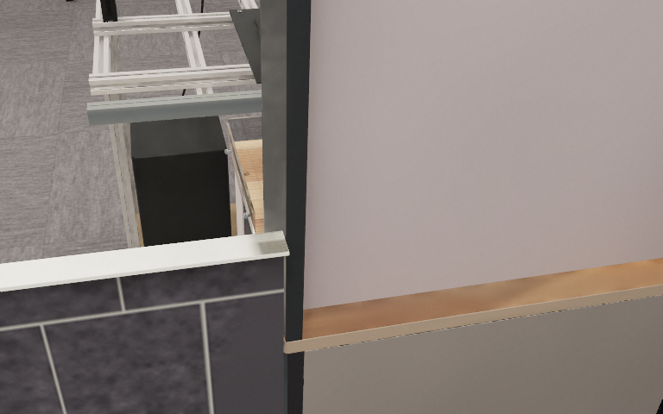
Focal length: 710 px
Going by depth from the camera, is pixel <622, 305> the nearer one relative to pixel <636, 21>? Answer yes or no.
=> no
Going by depth from the camera, is pixel <543, 19> the nearer one relative to pixel <657, 127>? Answer yes or no.
=> yes
Going by depth from the camera, is pixel <59, 177> the nearer one relative to pixel <473, 225>? Answer yes or no.
=> no
